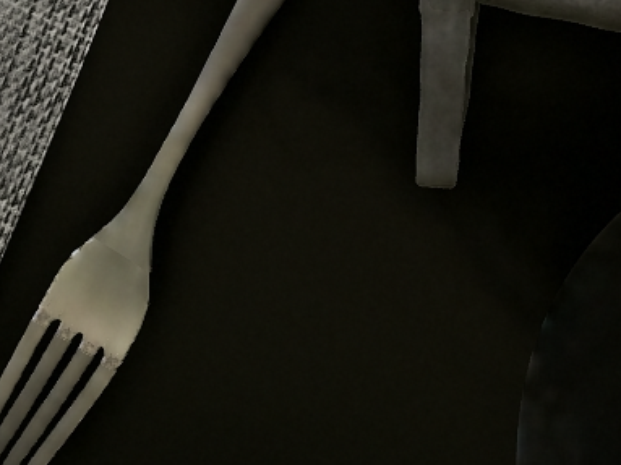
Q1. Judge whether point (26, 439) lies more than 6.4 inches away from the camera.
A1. Yep

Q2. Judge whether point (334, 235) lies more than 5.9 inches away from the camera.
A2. Yep

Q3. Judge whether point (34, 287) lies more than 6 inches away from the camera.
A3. Yep

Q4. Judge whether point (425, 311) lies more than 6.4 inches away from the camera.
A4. Yep

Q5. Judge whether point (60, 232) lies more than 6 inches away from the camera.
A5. Yep

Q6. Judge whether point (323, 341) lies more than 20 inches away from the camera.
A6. Nope

